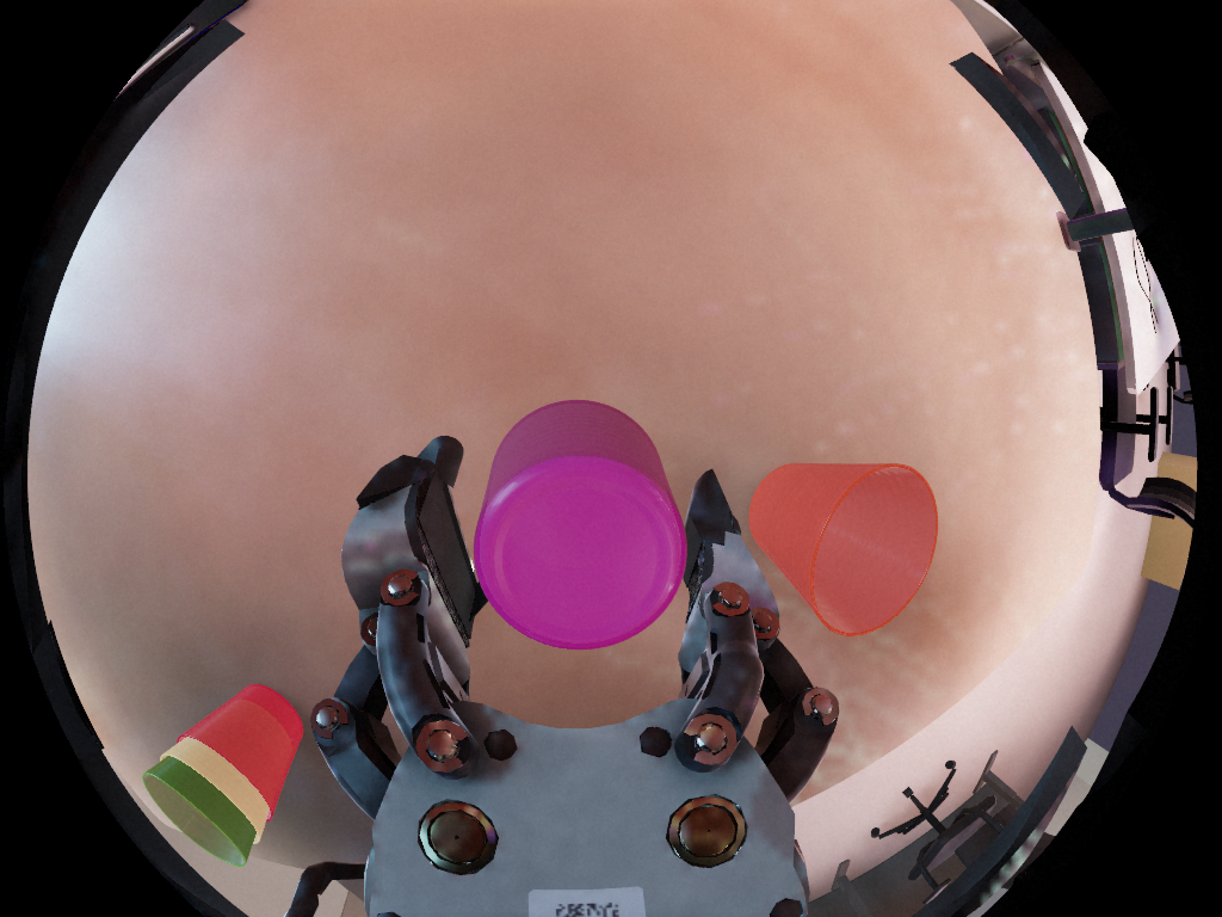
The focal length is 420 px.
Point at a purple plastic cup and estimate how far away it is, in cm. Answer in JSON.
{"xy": [555, 514], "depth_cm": 10.1}
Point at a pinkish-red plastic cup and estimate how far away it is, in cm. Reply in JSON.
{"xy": [265, 737], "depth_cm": 16.0}
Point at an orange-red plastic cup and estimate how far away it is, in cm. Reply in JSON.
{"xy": [822, 542], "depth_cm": 22.4}
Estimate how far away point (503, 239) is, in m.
0.190
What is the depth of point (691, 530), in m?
0.113
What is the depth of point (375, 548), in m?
0.078
